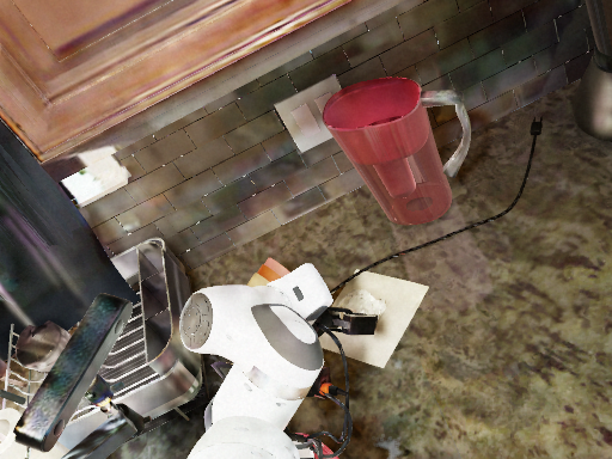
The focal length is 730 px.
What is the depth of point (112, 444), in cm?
80.6
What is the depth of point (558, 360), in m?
0.988
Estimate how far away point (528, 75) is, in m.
1.306
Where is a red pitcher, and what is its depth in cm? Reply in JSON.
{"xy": [395, 158], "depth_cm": 113.5}
